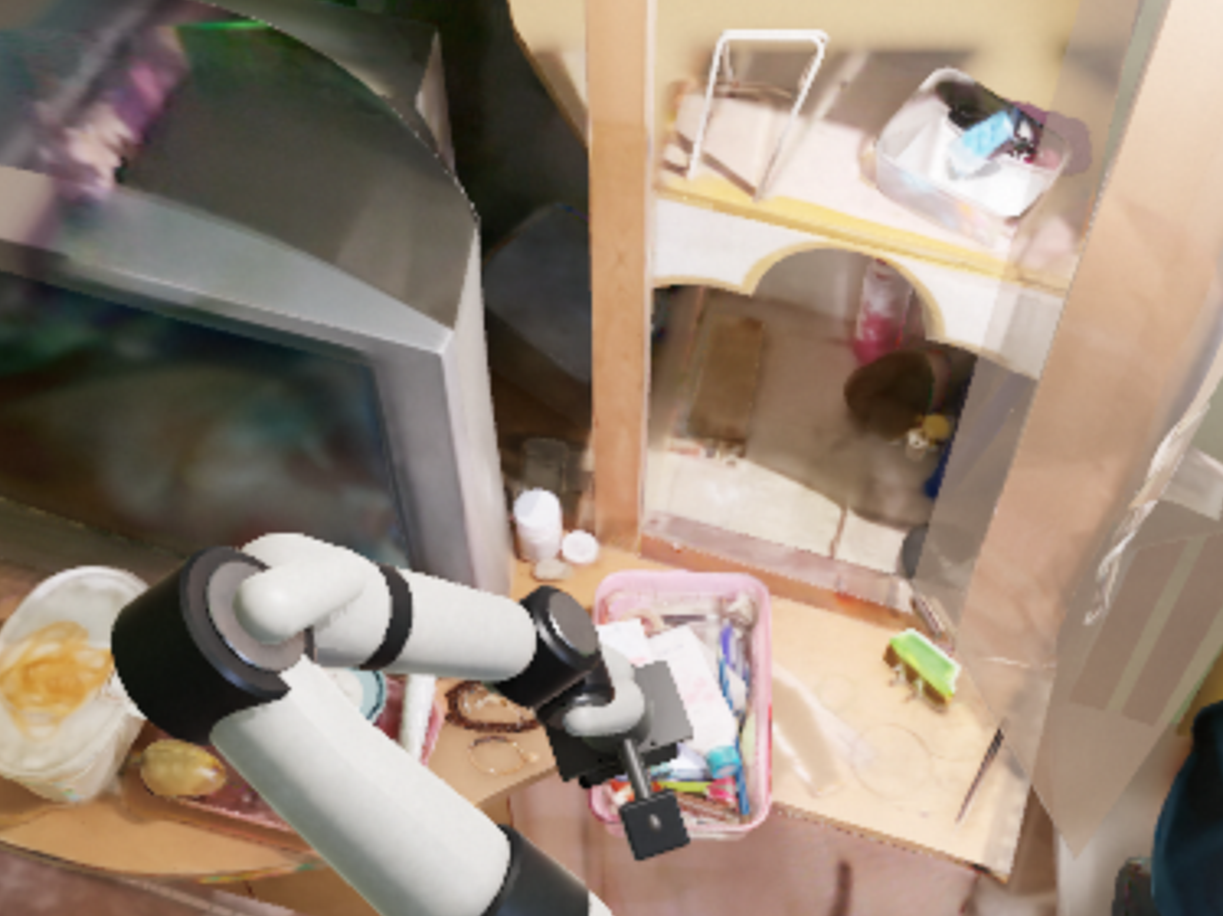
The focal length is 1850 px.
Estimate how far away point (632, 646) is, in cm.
155.1
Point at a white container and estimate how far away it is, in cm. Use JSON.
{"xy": [44, 724], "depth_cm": 148.8}
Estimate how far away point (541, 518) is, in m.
1.602
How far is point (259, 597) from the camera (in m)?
0.923
